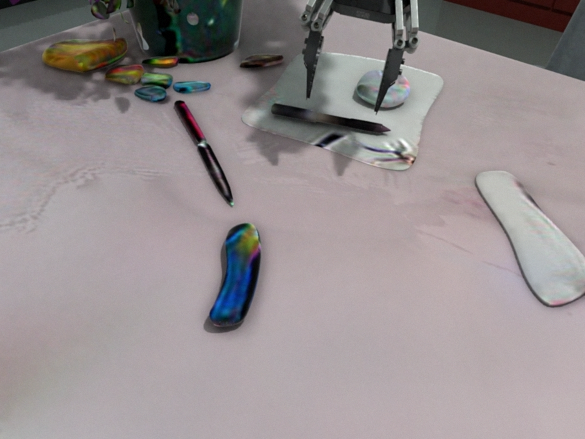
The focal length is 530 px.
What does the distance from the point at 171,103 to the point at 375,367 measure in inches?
16.40

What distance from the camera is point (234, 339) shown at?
1.258ft

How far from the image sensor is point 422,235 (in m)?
0.478

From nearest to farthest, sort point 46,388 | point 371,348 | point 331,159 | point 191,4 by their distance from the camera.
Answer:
point 46,388, point 371,348, point 331,159, point 191,4

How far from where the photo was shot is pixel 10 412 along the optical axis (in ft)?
1.063

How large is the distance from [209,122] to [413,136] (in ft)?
0.768

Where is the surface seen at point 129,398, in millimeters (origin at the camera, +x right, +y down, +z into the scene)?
(-105, 116, 341)

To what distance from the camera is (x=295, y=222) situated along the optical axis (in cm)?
48.6

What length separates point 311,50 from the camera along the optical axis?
483 mm

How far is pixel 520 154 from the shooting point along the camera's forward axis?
1.894 ft

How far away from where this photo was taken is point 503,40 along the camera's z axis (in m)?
2.169

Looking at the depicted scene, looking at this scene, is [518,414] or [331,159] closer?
[518,414]

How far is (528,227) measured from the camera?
482mm

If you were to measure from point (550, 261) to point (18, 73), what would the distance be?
0.662 m

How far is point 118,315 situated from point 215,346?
0.078 metres

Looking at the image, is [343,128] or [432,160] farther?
[343,128]

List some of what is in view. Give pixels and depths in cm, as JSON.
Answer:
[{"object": "long off-white slab", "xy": [550, 266], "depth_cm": 44.7}, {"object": "blue trinket", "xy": [241, 269], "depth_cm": 41.7}, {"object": "multicoloured trinket", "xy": [134, 73], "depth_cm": 66.5}, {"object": "slim black-red rod", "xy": [214, 167], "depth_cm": 53.8}, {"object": "brown trinket", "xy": [247, 61], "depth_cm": 71.4}, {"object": "gold trinket", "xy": [74, 53], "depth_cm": 68.6}]

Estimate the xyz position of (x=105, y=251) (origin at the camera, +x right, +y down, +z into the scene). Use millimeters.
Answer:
(-157, 27, 441)
